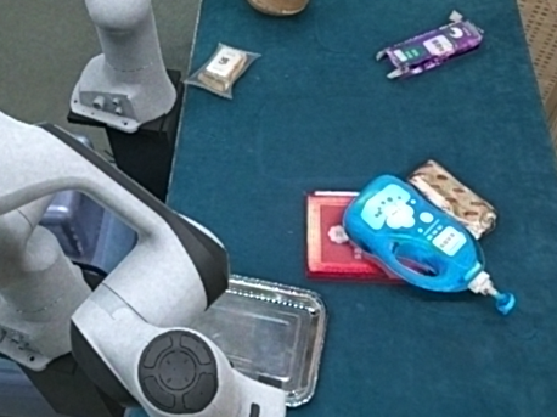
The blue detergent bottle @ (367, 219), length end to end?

22 cm

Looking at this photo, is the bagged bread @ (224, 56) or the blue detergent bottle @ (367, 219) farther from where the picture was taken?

the bagged bread

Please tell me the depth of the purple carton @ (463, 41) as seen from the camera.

144 cm

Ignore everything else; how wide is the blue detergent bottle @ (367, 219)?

13 cm

